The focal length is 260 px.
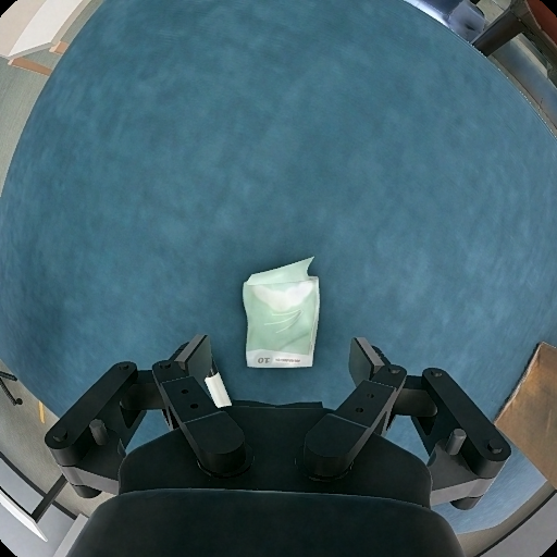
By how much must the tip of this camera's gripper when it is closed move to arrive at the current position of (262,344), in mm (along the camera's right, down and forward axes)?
(-14, 12, 60)

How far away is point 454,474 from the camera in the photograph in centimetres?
4.7

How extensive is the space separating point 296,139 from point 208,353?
0.562 ft

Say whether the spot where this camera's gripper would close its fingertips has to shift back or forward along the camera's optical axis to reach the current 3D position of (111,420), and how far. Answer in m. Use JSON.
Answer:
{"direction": "back", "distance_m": 0.080}

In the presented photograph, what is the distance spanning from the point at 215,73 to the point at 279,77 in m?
0.06

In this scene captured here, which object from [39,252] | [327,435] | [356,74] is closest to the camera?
[327,435]

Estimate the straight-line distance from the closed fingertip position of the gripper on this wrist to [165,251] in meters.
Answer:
0.13

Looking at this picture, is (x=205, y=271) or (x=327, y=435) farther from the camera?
(x=205, y=271)

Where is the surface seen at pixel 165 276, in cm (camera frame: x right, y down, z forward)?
(-9.9, -0.1, 21.7)

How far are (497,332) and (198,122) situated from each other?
0.37 m

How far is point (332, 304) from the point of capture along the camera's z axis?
217 millimetres

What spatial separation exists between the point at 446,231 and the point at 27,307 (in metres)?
0.48

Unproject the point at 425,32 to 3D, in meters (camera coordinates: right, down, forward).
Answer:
(0.157, -0.263, 0.160)

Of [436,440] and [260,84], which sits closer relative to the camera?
[436,440]

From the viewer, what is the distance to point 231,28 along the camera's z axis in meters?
0.17

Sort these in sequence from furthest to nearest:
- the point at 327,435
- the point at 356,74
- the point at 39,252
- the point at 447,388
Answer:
1. the point at 39,252
2. the point at 356,74
3. the point at 447,388
4. the point at 327,435

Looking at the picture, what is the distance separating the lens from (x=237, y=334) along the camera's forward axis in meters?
0.23

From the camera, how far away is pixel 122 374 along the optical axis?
0.292 ft

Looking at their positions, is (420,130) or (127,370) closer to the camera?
(127,370)

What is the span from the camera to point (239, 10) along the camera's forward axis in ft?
0.54

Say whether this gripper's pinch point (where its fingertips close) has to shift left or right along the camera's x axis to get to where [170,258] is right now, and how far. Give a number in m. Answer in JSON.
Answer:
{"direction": "left", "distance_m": 0.094}

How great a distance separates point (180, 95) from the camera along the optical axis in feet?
0.61

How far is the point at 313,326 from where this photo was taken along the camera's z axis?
206 mm

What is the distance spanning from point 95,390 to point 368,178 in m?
0.22

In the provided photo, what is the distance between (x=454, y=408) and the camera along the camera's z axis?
0.222 feet

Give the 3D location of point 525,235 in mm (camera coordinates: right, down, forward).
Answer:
(275, -48, 198)

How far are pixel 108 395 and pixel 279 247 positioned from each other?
16.3cm
